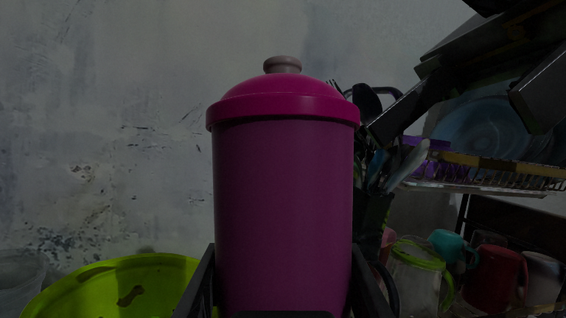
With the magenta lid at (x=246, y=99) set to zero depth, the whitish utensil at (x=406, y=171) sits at 21.4 centimeters.
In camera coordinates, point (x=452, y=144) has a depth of 56.6 centimeters.
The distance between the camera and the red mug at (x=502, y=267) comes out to 46.7 centimeters.
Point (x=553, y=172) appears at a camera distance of 40.9 centimeters.
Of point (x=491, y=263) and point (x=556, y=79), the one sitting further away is point (x=491, y=263).
